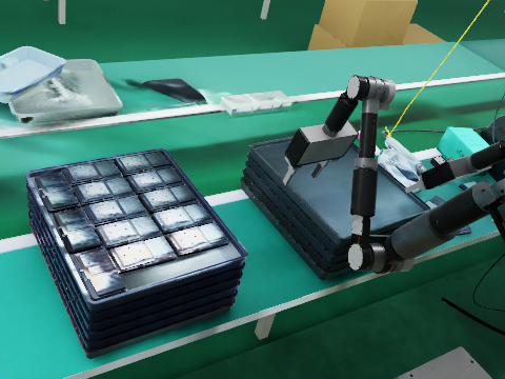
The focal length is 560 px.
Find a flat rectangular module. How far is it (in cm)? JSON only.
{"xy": [136, 208], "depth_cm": 120.4}
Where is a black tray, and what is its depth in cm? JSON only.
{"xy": [251, 173], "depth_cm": 156.7}
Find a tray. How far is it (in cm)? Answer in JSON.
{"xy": [206, 263], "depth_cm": 113.5}
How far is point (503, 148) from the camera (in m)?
1.241
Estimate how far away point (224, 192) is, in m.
1.613
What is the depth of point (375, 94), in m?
1.154
